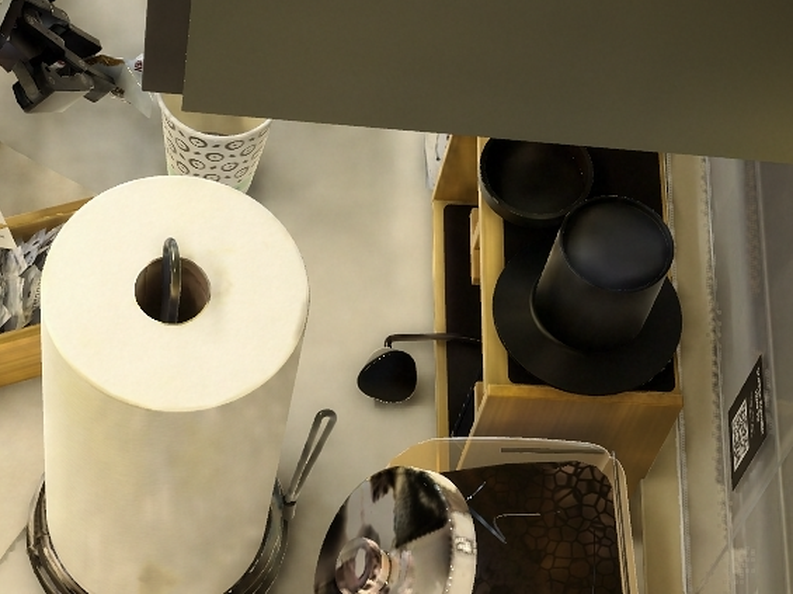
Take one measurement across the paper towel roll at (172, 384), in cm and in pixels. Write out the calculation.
Physical size ≈ 13.9 cm
Edges: (42, 384), (294, 384)
Apparent size = 294 - 42 = 252 px
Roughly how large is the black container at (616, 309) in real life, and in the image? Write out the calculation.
Physical size ≈ 11.6 cm
Edges: (520, 367), (673, 245)
Apparent size = √((673 - 520)² + (367 - 245)²) = 196 px
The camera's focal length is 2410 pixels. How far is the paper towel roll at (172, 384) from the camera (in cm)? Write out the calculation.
Distance from the camera = focal length · physical size / apparent size = 2410 · 13.9 / 252 = 132.9 cm
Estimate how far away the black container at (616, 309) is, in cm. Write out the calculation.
Distance from the camera = focal length · physical size / apparent size = 2410 · 11.6 / 196 = 142.6 cm
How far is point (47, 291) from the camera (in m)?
1.280
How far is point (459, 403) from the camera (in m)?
1.613
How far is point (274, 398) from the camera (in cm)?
129.3
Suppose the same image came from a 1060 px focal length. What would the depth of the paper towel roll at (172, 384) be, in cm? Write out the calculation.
Distance from the camera = focal length · physical size / apparent size = 1060 · 13.9 / 252 = 58.5 cm
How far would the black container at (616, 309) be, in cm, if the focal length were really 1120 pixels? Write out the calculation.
Distance from the camera = focal length · physical size / apparent size = 1120 · 11.6 / 196 = 66.3 cm
